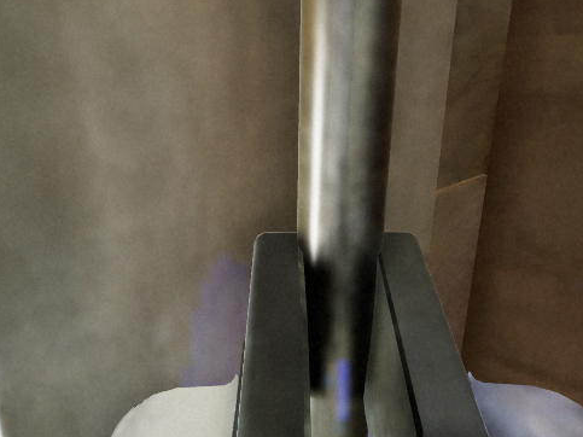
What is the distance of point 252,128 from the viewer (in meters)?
0.09

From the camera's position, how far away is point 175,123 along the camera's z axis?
7.8cm

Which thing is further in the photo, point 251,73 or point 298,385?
point 251,73

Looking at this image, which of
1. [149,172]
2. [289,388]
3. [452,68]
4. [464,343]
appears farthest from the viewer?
[464,343]

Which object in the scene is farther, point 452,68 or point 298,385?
point 452,68

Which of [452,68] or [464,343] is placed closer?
[452,68]

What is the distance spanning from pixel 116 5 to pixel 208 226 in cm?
3.8

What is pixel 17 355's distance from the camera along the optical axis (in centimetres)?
7.0

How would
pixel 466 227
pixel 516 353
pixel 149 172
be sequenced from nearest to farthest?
1. pixel 149 172
2. pixel 466 227
3. pixel 516 353

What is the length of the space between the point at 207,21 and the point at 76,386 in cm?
6.0

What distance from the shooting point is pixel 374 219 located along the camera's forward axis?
65 mm

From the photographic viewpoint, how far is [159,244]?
0.08m

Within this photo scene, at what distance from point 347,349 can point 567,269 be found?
2.701 feet

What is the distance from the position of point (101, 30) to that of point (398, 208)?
8.6cm

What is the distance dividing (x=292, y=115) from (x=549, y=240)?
0.80 metres

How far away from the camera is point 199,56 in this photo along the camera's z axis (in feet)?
0.26

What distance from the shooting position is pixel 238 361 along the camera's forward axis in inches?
4.01

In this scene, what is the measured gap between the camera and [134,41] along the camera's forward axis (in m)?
0.07

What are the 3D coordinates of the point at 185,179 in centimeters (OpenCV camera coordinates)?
(-1.7, -0.6, 8.2)

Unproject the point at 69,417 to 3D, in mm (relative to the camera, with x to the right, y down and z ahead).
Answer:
(-35, 31, 78)

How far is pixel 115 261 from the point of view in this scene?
0.08m

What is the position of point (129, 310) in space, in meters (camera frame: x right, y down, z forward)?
(-0.026, 0.015, 0.081)

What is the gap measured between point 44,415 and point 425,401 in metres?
0.06
